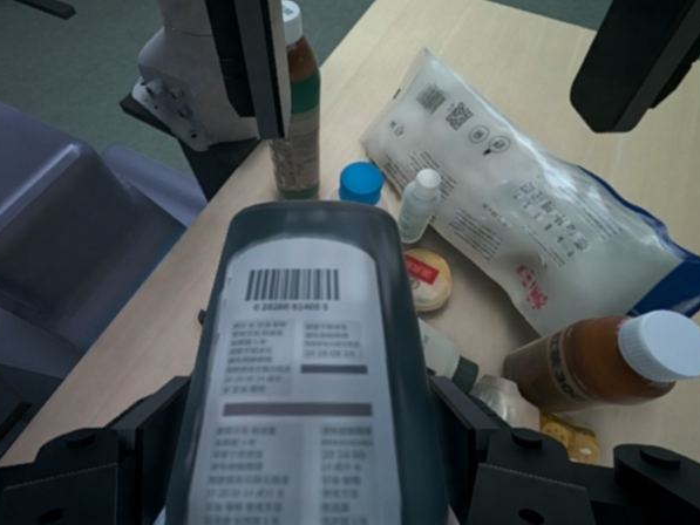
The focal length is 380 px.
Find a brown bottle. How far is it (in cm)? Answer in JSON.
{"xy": [555, 368], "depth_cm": 28.0}
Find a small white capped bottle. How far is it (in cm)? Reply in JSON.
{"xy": [418, 211], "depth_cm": 37.5}
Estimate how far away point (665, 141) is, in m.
0.51
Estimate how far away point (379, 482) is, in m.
0.08
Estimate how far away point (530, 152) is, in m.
0.35
